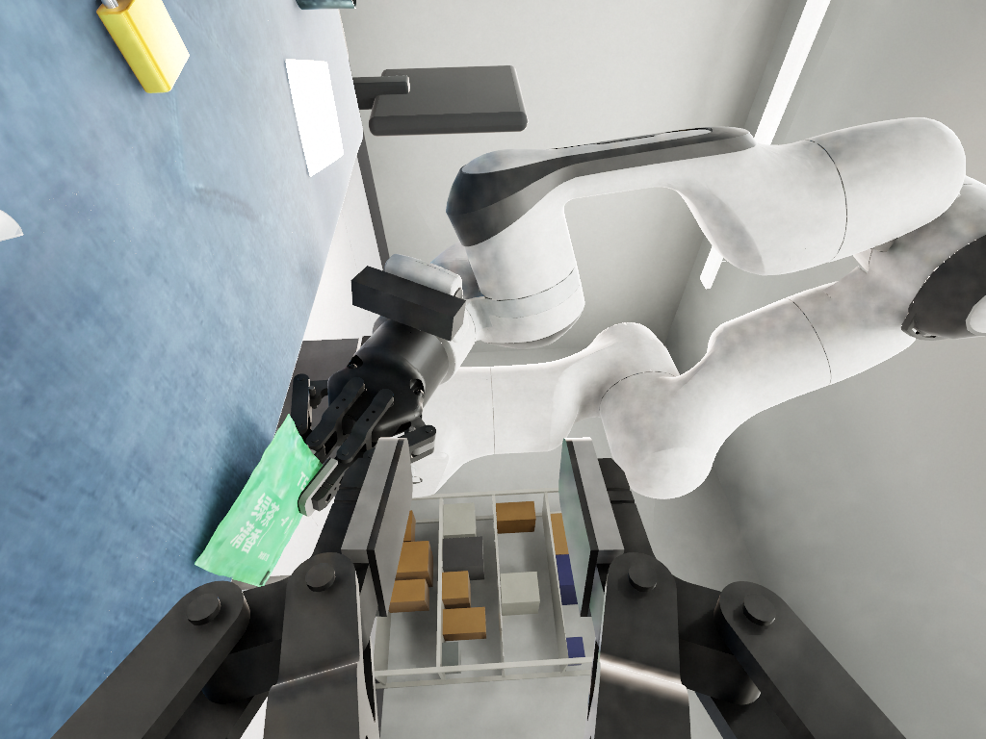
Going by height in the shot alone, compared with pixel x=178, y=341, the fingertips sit lower.
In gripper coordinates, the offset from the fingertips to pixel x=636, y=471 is 6 in to the right, 11 in down and 12 in forward.
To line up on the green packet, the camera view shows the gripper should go down.
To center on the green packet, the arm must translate left.
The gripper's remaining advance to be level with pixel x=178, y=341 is 5 in.
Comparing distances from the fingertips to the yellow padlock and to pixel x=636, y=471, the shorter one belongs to the yellow padlock.
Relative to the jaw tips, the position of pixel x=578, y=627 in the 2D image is lower.
